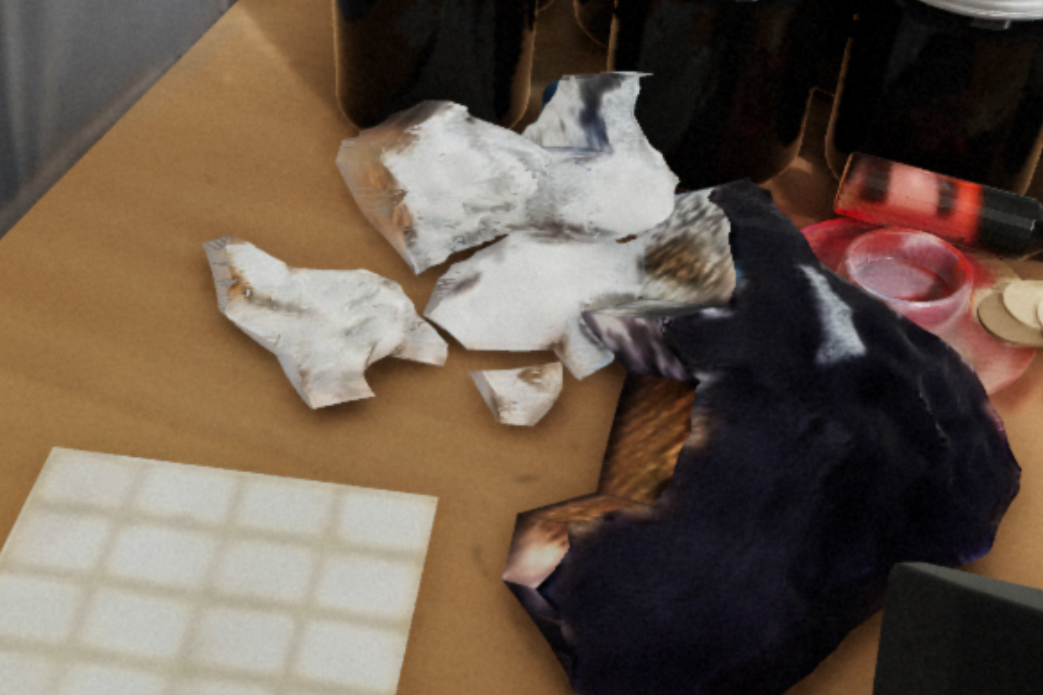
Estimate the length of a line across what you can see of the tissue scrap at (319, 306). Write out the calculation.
True size ≈ 3.9 cm
Endpoints: (271, 351), (359, 269)
Size in pixels = sqrt((359 - 271)^2 + (351 - 269)^2) = 120 px
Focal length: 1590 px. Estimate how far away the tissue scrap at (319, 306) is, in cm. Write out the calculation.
Distance from the camera = focal length * true size / size in pixels = 1590 * 3.9 / 120 = 51.7 cm
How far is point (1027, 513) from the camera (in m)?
0.474
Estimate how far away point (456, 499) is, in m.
0.474
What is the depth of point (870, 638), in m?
0.440
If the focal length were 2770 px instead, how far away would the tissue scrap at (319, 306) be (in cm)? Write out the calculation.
Distance from the camera = focal length * true size / size in pixels = 2770 * 3.9 / 120 = 90.0 cm
